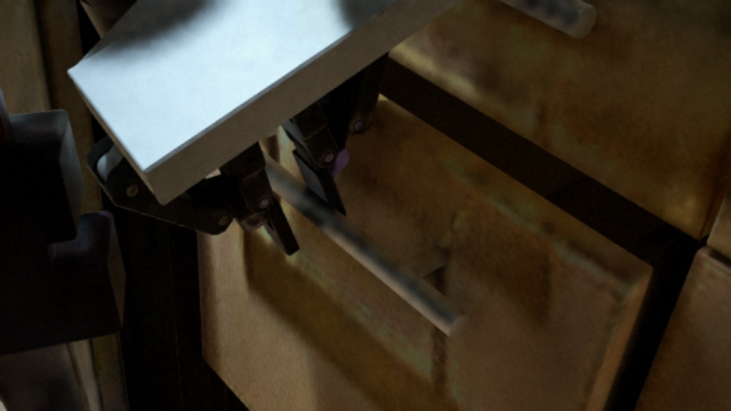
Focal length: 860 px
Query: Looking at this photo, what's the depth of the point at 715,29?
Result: 28.7 centimetres
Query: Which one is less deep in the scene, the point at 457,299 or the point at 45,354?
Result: the point at 45,354
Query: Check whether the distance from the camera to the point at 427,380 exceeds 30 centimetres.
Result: yes
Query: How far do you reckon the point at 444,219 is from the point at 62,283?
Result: 22.3 centimetres
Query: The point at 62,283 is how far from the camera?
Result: 16.4 centimetres
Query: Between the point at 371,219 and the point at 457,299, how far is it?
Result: 5.9 centimetres
